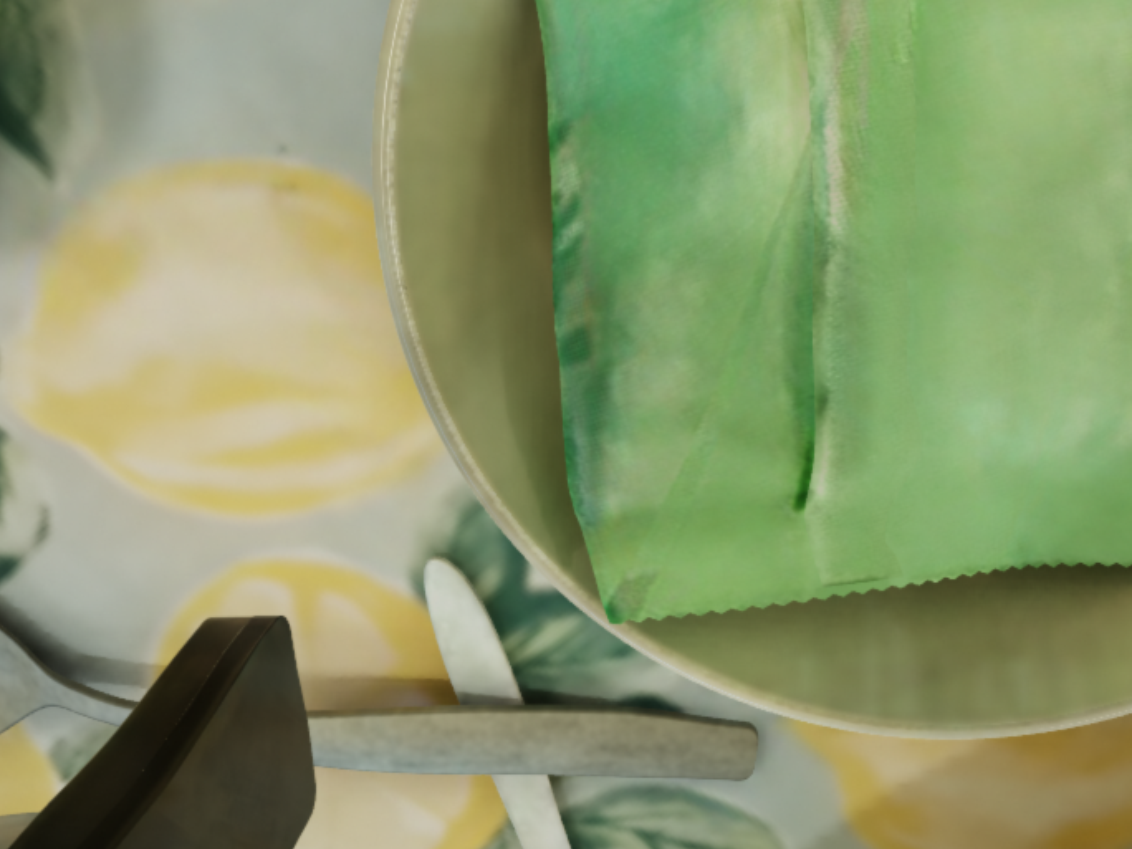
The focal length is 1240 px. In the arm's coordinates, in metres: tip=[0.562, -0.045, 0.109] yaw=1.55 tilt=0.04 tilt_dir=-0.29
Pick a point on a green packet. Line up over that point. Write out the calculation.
Green packet: at (808, 270)
Spot straight below the gripper: (750, 498)
Gap right in the image ≈ 0.007 m
Gap up in the image ≈ 0.028 m
Image right, in the arm's axes = (cos(yaw), sin(yaw)) = (cos(1.55), sin(1.55)) = (0.021, 1.000)
Image up, in the arm's axes = (-sin(yaw), cos(yaw)) = (-1.000, 0.021)
Move = gap right · image right + gap up · image up = 0.007 · (0.021, 1.000) + 0.028 · (-1.000, 0.021) = (-0.028, 0.008) m
Goal = tip + move = (0.562, -0.045) + (-0.028, 0.008) = (0.534, -0.037) m
Distance to move = √((-0.028)² + 0.008²) = 0.029 m
Already lined up (within 0.02 m)? 0.029 ≥ 0.02, so no
